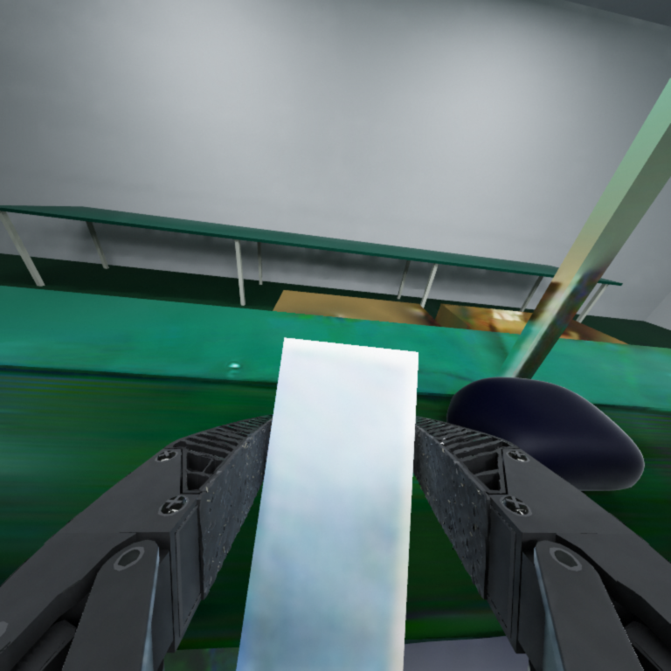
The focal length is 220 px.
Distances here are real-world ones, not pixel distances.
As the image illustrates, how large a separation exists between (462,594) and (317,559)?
0.292m

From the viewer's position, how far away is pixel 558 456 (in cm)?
30.6

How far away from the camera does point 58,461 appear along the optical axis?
0.308 m

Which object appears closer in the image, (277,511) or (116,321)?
(277,511)

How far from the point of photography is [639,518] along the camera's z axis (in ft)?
1.097

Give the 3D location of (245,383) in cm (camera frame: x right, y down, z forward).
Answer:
(-19.4, 10.5, 48.0)

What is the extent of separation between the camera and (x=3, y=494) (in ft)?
0.887

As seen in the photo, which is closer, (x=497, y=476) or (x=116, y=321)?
(x=497, y=476)

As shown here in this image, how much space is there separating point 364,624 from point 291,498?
4.9 centimetres

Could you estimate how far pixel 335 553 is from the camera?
8.5 centimetres

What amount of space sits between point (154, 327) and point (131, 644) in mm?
760

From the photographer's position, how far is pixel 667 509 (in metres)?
0.351

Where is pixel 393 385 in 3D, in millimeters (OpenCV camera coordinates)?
(25, 22, 96)

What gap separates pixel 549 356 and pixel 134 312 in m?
1.351

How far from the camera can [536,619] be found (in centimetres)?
4.1

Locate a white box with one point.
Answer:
(304, 574)

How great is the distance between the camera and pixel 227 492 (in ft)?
0.215

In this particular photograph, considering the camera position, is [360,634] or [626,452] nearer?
[360,634]
